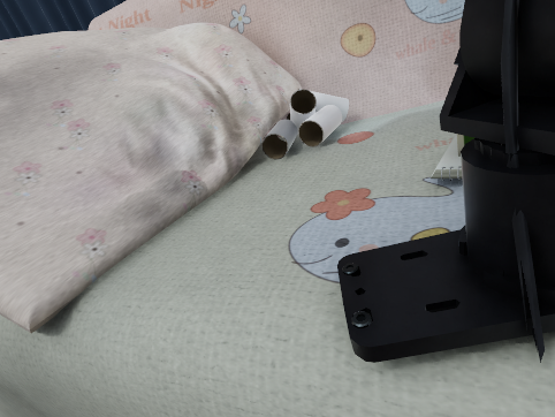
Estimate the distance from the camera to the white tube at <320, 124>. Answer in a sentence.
Along the camera's viewing axis, the white tube at <320, 124> is 46.3 centimetres out.
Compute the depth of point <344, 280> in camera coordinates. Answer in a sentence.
By my estimate, point <344, 280> is 17.5 centimetres from the camera.
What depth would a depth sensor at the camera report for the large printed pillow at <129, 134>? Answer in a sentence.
The large printed pillow at <129, 134> sits 44.4 centimetres from the camera.
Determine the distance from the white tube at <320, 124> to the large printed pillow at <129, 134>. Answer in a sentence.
Measured in 3D, the distance from the white tube at <320, 124> to the large printed pillow at <129, 134> is 27.4 centimetres.
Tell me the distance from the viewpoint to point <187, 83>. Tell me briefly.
Point <187, 83> appears at a camera distance of 51.4 centimetres.
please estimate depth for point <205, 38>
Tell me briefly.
The camera is separated from point <205, 38> by 63.2 centimetres.
